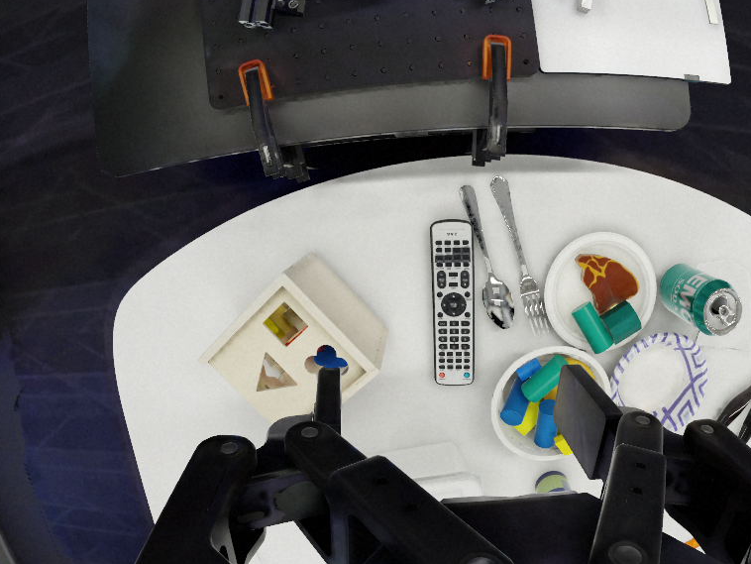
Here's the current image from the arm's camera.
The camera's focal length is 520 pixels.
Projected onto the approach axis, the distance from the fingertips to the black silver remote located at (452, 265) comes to 17 in.
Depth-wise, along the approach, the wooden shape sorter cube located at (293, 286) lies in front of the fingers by 13 in.
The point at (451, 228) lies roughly 17 in from the fingertips.
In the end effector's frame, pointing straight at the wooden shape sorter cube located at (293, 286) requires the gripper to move down.
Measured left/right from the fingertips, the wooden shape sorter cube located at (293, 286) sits 4 in to the left.
